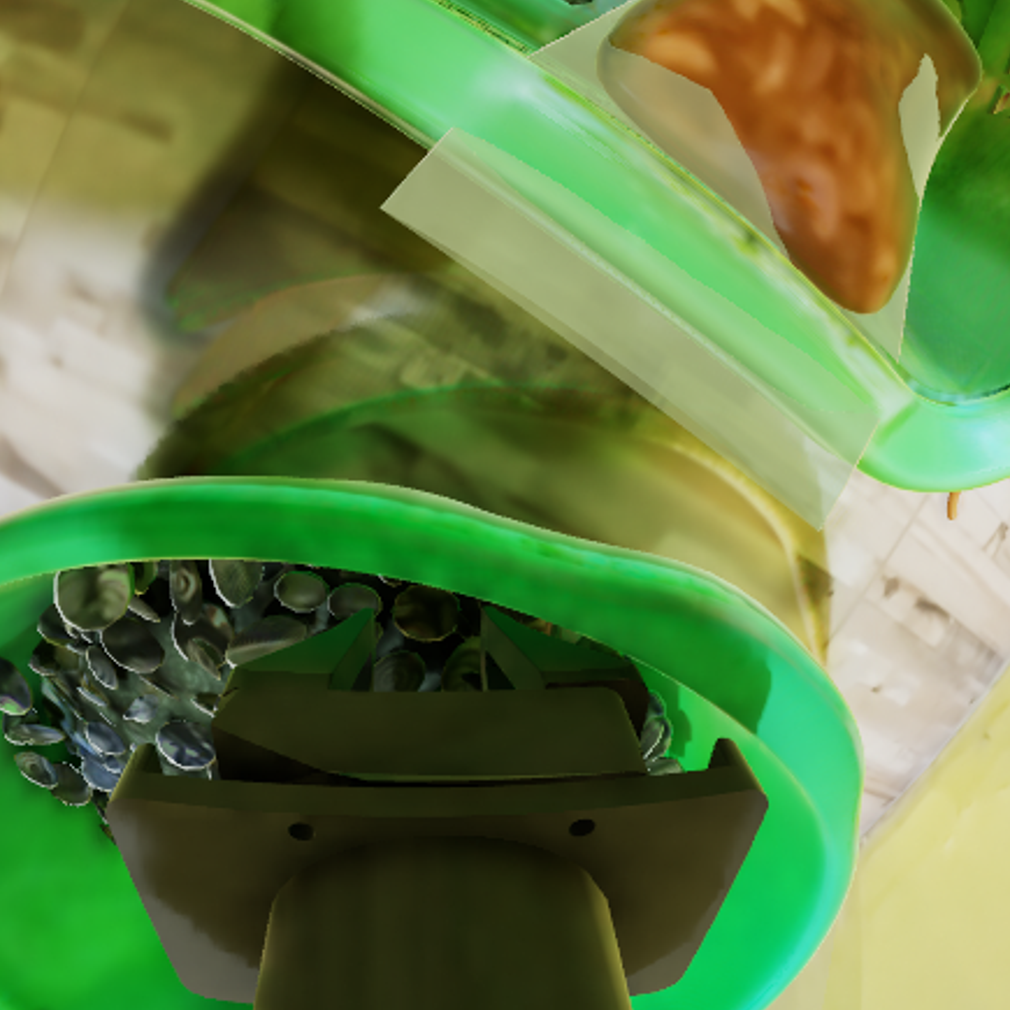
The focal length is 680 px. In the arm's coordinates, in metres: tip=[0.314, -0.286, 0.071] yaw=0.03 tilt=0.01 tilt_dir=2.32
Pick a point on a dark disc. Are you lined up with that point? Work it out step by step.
Dark disc: at (430, 604)
Spot straight below the gripper: (427, 607)
Gap right in the image: about 0.000 m
Gap up in the image: about 0.001 m
Image right, in the arm's axes = (cos(yaw), sin(yaw)) = (cos(0.03), sin(0.03)) = (1.000, 0.030)
Image up, in the arm's axes = (-sin(yaw), cos(yaw)) = (-0.030, 1.000)
Move = gap right * image right + gap up * image up = 0.000 * (1.000, 0.030) + 0.001 * (-0.030, 1.000) = (0.000, 0.001) m
Goal = tip + move = (0.314, -0.286) + (0.000, 0.001) = (0.314, -0.285) m
Distance to move = sqrt(0.000^2 + 0.001^2) = 0.001 m
Lined up (within 0.02 m)? 0.001 < 0.02, so yes
